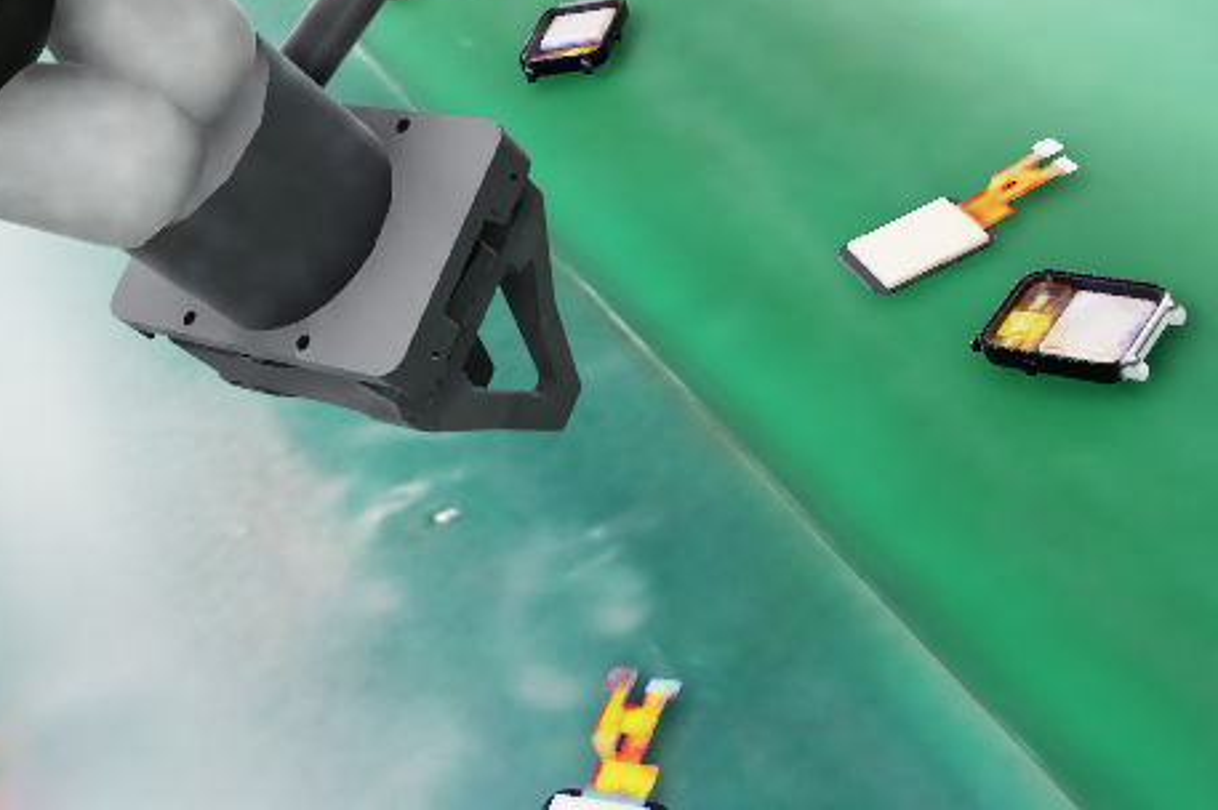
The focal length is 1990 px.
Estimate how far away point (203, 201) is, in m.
0.420
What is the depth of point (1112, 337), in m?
0.548
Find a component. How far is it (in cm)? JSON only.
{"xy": [616, 774], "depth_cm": 48.6}
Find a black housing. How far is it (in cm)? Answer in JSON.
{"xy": [1104, 310], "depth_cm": 55.8}
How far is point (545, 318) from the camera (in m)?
0.509
